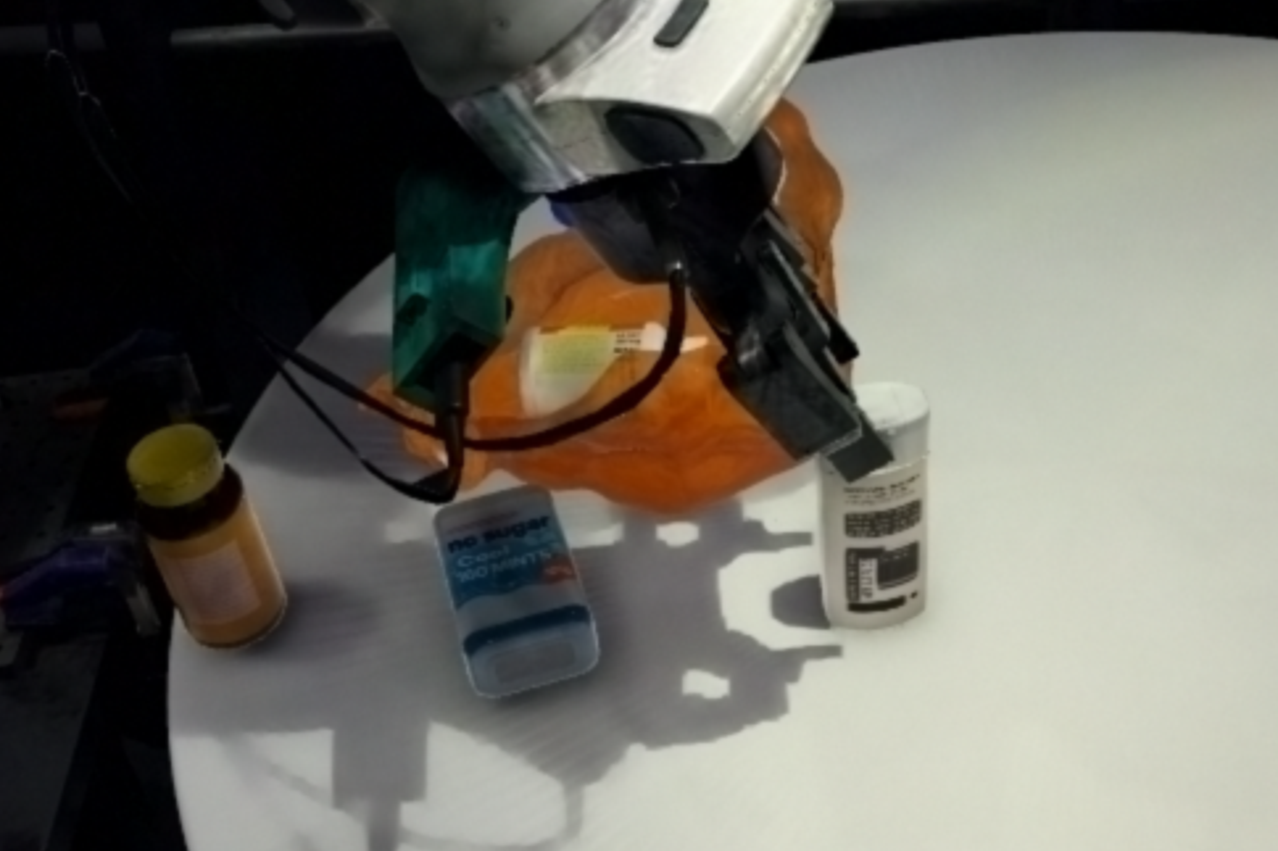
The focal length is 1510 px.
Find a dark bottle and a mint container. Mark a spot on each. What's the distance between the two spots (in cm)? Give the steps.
Dark bottle: at (193, 554), depth ≈ 67.4 cm
Mint container: at (507, 604), depth ≈ 65.9 cm
Difference across the image ≈ 14.2 cm
Depth difference = 67.4 − 65.9 = 1.5 cm
Straight-line distance = √(difference across the image² + depth difference²) = √(14.2² + 1.5²) = 14.3 cm
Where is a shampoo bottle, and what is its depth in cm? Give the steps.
Position in the image: (878, 528)
Edges: (819, 542), (927, 539)
Apparent size = √((927 − 819)² + (542 − 539)²) = 108 px
Physical size ≈ 4.6 cm
Distance = focal length × physical size ÷ apparent size = 1510 × 4.6 ÷ 108 = 64.3 cm
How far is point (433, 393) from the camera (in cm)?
49.5
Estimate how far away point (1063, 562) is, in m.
0.685
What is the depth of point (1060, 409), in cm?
76.3
